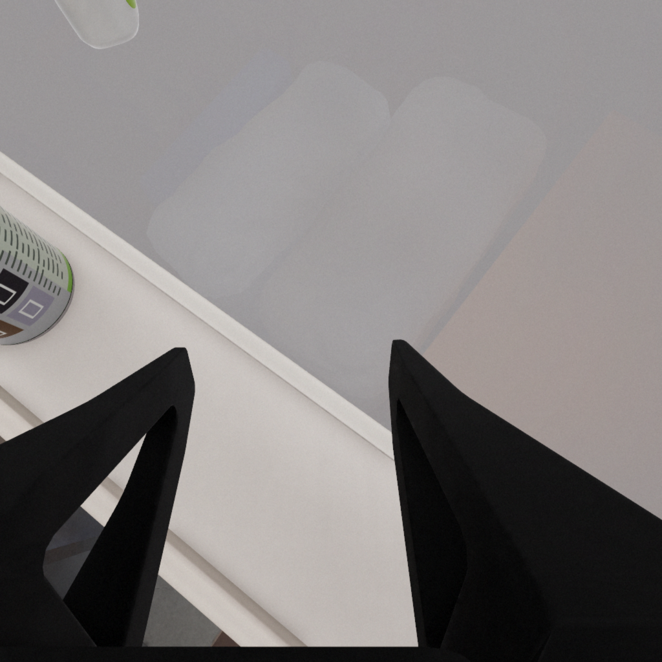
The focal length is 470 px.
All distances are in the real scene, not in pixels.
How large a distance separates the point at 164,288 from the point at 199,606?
15.9 centimetres

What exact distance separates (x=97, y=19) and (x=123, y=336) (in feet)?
0.682

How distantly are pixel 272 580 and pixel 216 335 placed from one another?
12.9 cm

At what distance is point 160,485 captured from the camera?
0.331 ft

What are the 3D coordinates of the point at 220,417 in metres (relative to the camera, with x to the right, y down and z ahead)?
(-0.059, 0.046, 0.251)

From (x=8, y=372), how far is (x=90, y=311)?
0.176ft

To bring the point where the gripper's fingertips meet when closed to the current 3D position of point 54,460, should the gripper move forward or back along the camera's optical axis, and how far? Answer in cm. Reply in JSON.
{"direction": "back", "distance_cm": 5.4}

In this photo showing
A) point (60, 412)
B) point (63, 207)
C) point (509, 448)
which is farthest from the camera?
point (63, 207)

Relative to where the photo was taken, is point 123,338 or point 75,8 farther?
point 75,8

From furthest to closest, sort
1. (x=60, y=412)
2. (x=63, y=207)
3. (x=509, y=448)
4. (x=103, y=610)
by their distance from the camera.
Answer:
(x=63, y=207) → (x=60, y=412) → (x=103, y=610) → (x=509, y=448)

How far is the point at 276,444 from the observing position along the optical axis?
0.810 ft

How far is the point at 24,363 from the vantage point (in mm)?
262

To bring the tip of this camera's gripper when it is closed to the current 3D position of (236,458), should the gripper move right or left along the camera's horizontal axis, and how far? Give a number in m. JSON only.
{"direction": "left", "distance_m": 0.039}

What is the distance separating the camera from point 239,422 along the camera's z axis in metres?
0.250

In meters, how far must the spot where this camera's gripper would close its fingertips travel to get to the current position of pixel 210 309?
0.151

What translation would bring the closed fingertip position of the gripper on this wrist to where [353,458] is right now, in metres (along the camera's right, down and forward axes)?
(0.022, 0.057, 0.126)

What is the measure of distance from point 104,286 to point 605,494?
277 millimetres

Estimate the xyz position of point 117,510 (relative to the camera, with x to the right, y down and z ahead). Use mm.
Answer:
(-44, 37, 98)

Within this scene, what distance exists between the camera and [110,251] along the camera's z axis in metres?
0.268

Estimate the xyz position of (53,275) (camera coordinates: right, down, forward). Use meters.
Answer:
(-0.148, -0.030, 0.252)

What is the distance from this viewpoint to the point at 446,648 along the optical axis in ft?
0.233

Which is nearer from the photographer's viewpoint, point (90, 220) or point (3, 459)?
point (3, 459)

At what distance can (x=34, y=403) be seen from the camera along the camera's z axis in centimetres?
25.6

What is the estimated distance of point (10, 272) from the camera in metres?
0.221

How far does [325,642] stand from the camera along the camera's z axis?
0.221m

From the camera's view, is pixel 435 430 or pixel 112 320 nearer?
pixel 435 430

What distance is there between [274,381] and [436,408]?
0.616 feet
